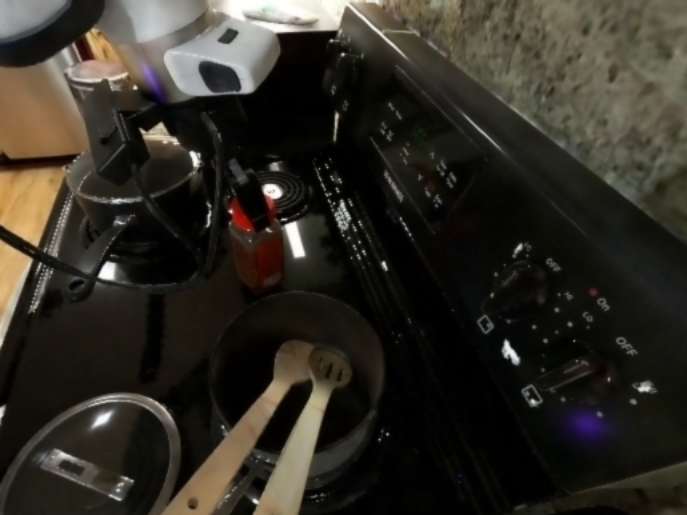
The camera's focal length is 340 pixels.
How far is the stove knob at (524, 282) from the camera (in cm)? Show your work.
Real size: about 5.4 cm
Edges: (504, 318), (536, 262)
Size in pixels = sqrt((536 - 504)^2 + (318 - 262)^2) = 64 px
Depth = focal length * real size / size in pixels = 340 * 5.4 / 64 = 28.7 cm
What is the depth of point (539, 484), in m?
0.34
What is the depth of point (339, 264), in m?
0.60
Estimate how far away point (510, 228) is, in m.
0.31
